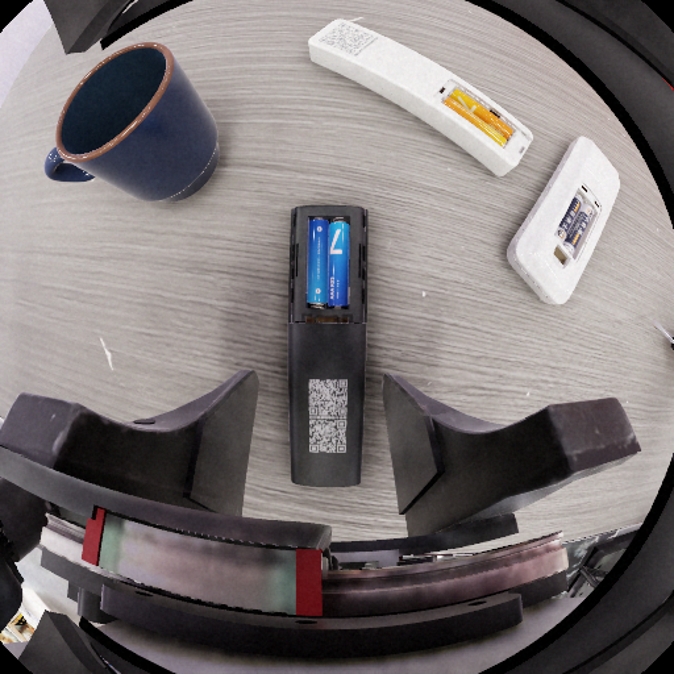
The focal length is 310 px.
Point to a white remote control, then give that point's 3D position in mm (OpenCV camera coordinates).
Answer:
[333, 50], at (-2, -172, 132)

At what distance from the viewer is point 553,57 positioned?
0.148 meters

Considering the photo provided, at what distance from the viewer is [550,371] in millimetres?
170

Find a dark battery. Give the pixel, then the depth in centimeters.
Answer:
[583, 219], 14.1 centimeters

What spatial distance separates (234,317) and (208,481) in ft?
0.331

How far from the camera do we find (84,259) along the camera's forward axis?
0.161m

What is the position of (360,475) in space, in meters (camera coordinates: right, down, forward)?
(0.013, 0.077, 0.162)

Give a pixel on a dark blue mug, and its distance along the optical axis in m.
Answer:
(133, 132), 0.081 m

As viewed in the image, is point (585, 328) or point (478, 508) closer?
point (478, 508)

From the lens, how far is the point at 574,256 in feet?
0.475

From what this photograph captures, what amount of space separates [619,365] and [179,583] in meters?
0.277

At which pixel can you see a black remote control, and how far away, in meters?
(331,448), 0.156 meters

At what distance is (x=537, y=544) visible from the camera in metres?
0.031

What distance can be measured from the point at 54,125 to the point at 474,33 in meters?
0.365

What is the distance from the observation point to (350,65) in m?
0.137

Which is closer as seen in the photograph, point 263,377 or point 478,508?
point 478,508

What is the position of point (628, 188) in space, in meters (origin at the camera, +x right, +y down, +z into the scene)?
(0.245, -0.124, 0.159)

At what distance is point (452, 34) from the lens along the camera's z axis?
14.9 cm

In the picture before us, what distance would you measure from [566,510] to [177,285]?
1.086ft

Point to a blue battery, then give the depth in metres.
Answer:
(319, 227), 0.149 metres

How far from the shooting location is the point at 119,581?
25 mm
